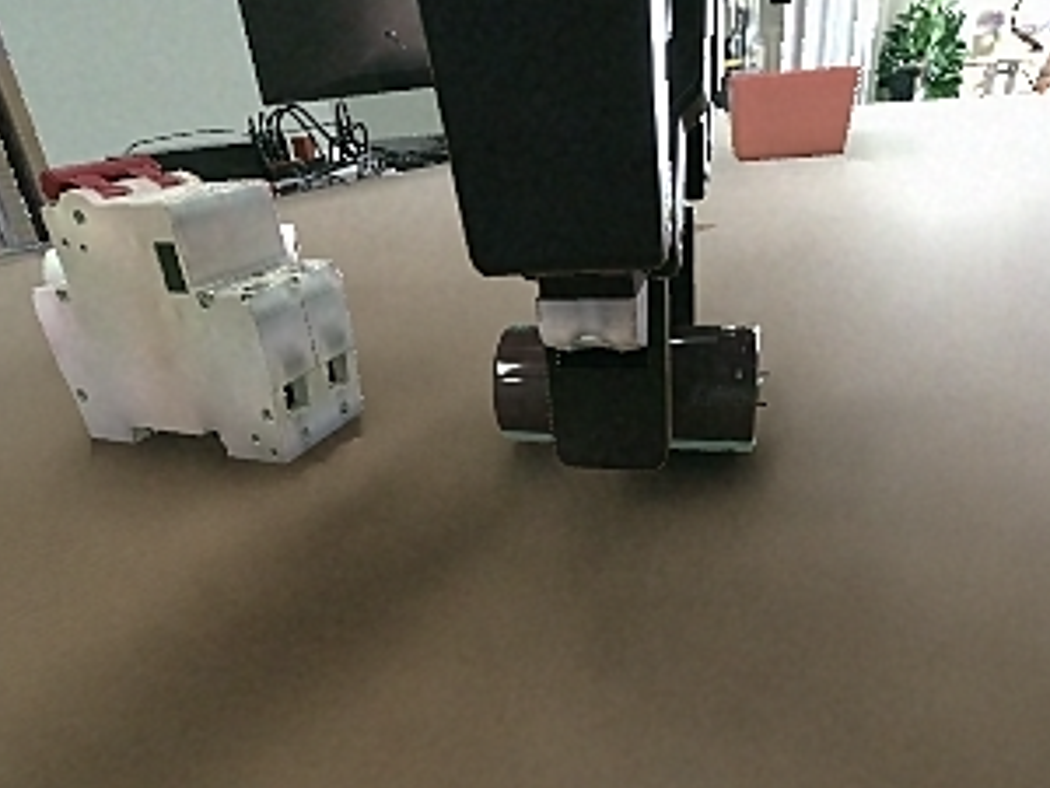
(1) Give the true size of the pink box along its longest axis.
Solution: 10.7 cm.
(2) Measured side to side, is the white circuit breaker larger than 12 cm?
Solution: No.
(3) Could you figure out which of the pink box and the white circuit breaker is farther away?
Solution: The pink box.
